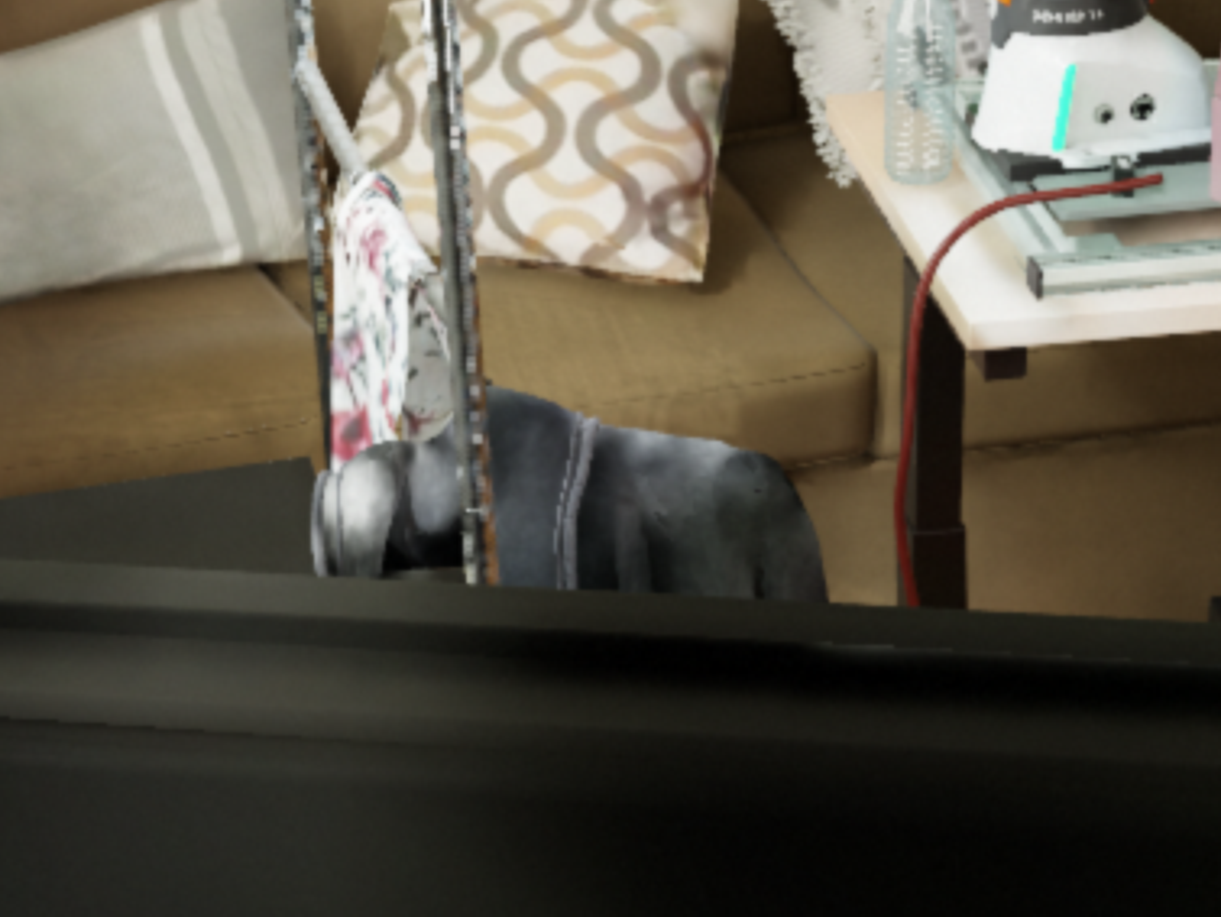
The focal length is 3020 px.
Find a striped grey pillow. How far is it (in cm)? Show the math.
Pixel: (69, 186)
Endpoints: (17, 49), (72, 287)
Size in the image = sqrt((72 - 17)**2 + (287 - 49)**2) = 244 px
Real size ~ 28.5 cm
Depth = focal length * real size / size in the image = 3020 * 28.5 / 244 = 352.7 cm
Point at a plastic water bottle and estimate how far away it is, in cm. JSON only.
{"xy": [934, 66], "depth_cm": 263.1}
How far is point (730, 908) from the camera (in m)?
0.882
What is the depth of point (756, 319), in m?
3.207
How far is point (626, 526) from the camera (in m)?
2.209
